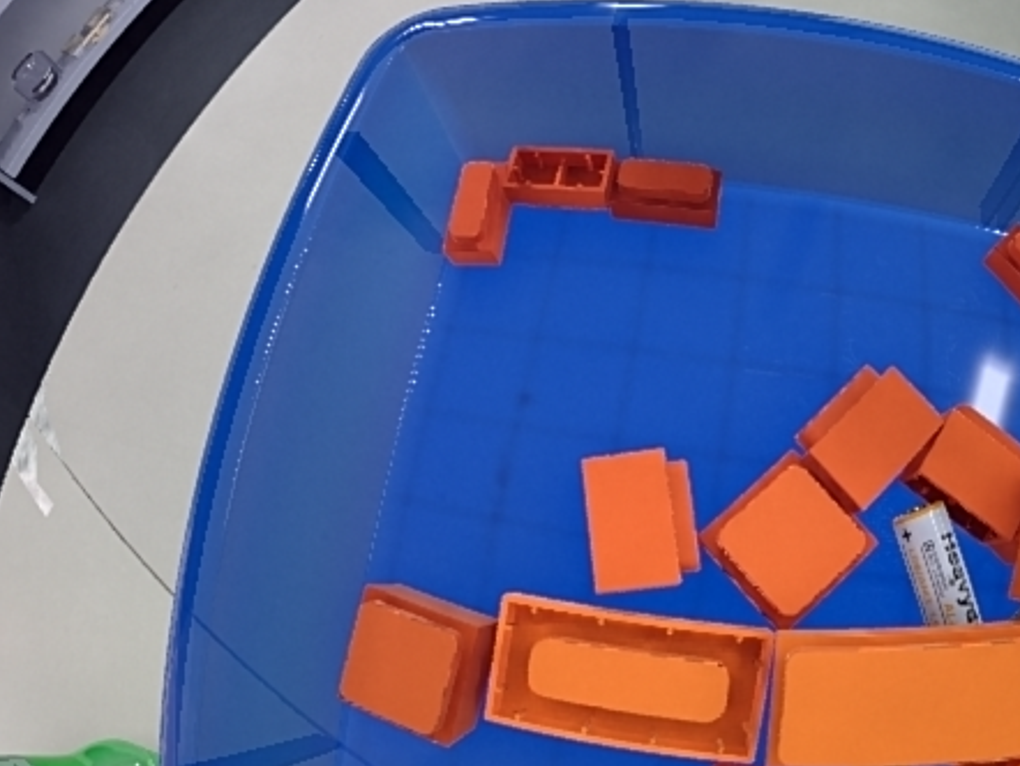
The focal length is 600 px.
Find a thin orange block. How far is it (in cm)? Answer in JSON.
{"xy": [686, 185], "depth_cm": 15.7}
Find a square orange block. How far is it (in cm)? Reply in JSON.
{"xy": [783, 534], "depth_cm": 12.7}
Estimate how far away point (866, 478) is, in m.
0.127
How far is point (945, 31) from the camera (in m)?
0.186
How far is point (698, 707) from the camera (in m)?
0.120
